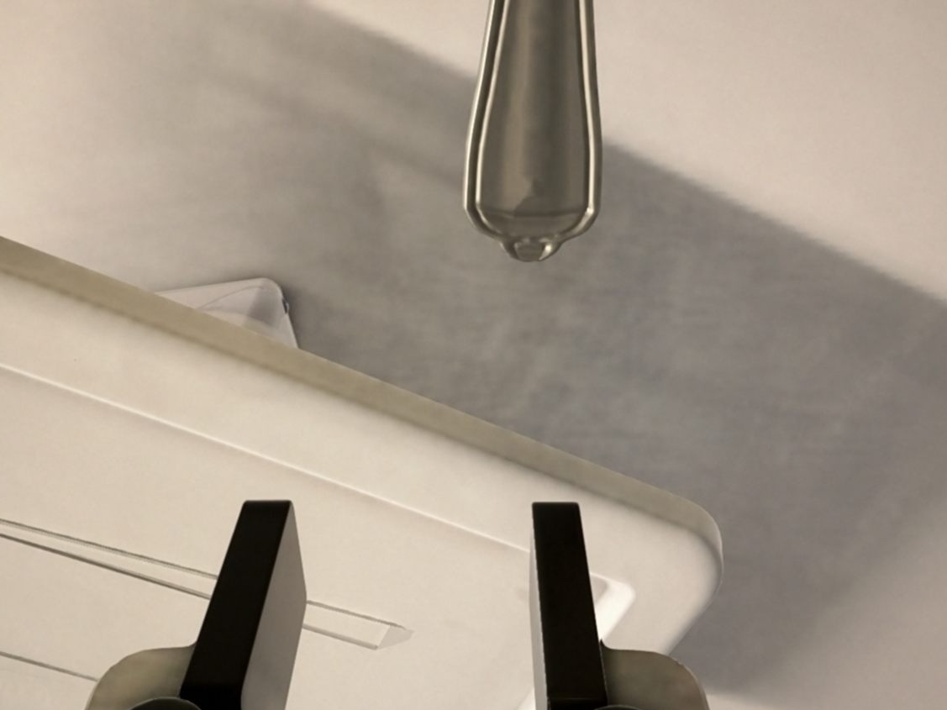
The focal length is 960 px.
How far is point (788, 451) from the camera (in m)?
0.393
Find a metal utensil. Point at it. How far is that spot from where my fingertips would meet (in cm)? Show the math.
Where the fingertips would meet: at (417, 547), depth ≈ 14.7 cm
Metal utensil: at (518, 196), depth ≈ 17.4 cm
Forward = object depth − fingertip depth = 17.4 − 14.7 = 2.7 cm
Right of the fingertips ≈ 1.6 cm
Down from the fingertips ≈ -6.0 cm
Distance = √(forward² + right² + down²) = √(2.7² + 1.6² + (-6.0)²) = 6.8 cm
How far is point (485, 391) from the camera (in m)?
0.374
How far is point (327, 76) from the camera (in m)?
0.306
